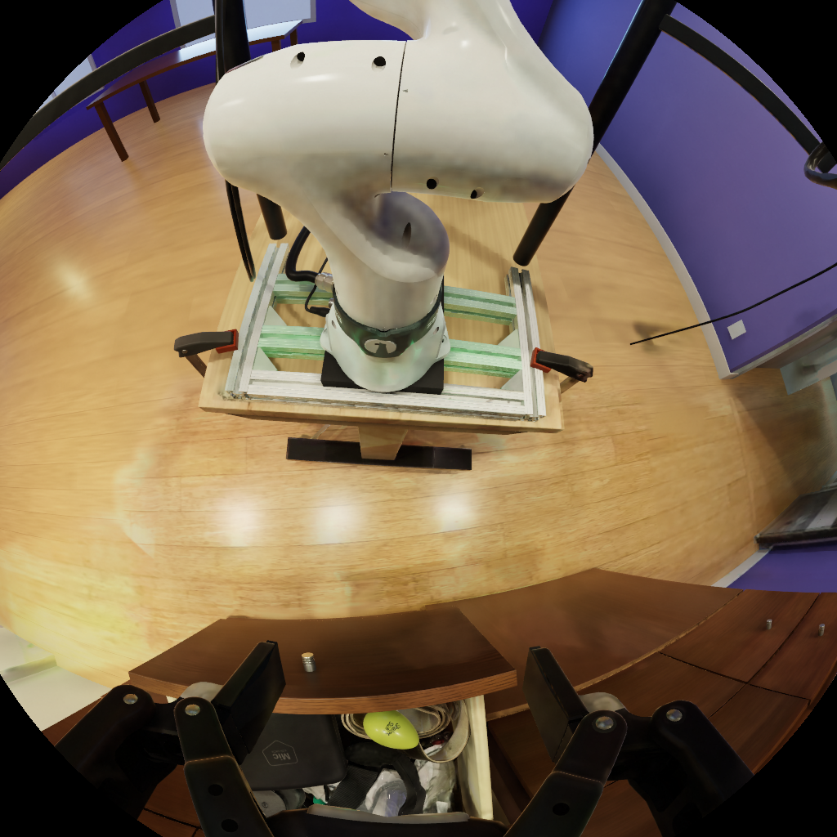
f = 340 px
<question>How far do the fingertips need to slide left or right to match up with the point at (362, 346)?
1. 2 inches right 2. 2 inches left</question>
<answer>2. 2 inches left</answer>
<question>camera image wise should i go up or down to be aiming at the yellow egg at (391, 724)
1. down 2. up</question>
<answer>1. down</answer>
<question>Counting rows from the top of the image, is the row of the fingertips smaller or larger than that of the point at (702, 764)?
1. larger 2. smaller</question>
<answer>2. smaller</answer>
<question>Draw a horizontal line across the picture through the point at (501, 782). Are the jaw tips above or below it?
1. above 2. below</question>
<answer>1. above</answer>
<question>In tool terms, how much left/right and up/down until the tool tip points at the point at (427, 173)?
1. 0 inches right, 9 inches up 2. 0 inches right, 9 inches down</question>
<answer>1. 0 inches right, 9 inches up</answer>
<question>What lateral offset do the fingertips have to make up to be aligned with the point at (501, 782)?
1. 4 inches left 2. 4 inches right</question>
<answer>2. 4 inches right</answer>
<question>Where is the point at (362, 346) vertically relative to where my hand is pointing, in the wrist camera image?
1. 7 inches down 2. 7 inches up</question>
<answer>2. 7 inches up</answer>
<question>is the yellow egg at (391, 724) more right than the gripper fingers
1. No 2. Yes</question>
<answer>1. No</answer>
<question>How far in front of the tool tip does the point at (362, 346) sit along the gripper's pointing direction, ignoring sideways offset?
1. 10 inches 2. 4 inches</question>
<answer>1. 10 inches</answer>
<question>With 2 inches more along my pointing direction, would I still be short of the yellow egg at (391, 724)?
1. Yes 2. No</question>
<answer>1. Yes</answer>
